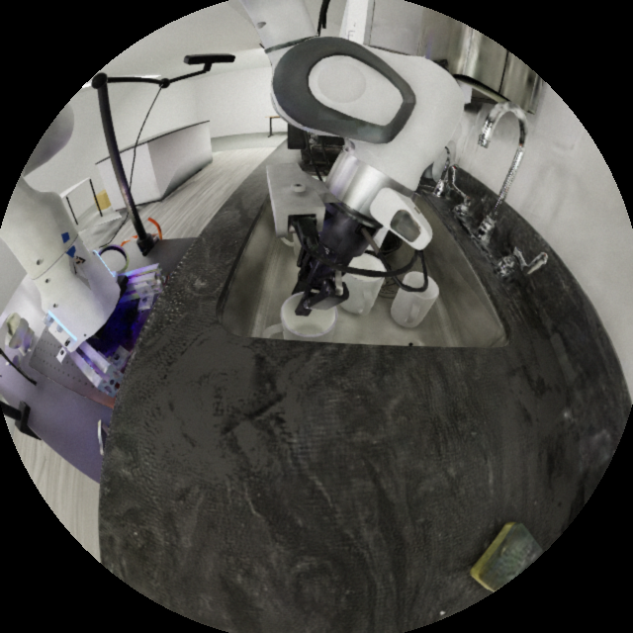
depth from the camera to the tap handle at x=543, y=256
Estimated at 0.190 metres.

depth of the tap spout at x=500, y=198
Estimated at 0.287 metres.

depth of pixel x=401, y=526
Estimated at 0.115 metres.

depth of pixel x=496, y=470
Estimated at 0.135 metres.

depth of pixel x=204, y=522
Estimated at 0.107 metres.

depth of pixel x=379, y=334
Estimated at 0.403 metres.

